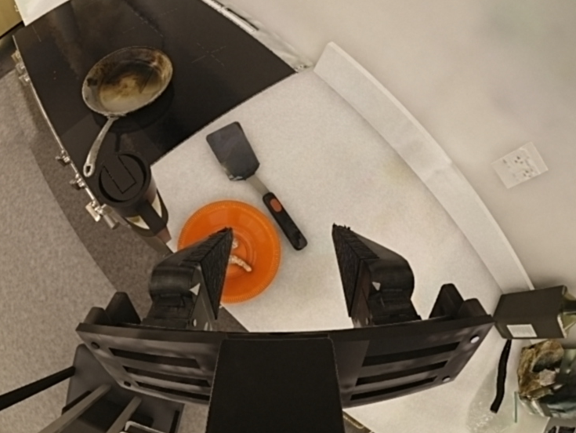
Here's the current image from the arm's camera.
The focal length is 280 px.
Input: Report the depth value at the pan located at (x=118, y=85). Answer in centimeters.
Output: 49.8
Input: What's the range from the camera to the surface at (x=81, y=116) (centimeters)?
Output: 45.8
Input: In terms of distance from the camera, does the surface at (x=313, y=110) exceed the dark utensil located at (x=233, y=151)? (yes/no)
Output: yes
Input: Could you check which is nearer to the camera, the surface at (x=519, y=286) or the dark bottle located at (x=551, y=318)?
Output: dark bottle located at (x=551, y=318)
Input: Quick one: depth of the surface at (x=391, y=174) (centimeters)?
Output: 62.6
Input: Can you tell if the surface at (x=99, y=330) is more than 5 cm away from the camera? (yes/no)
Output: yes
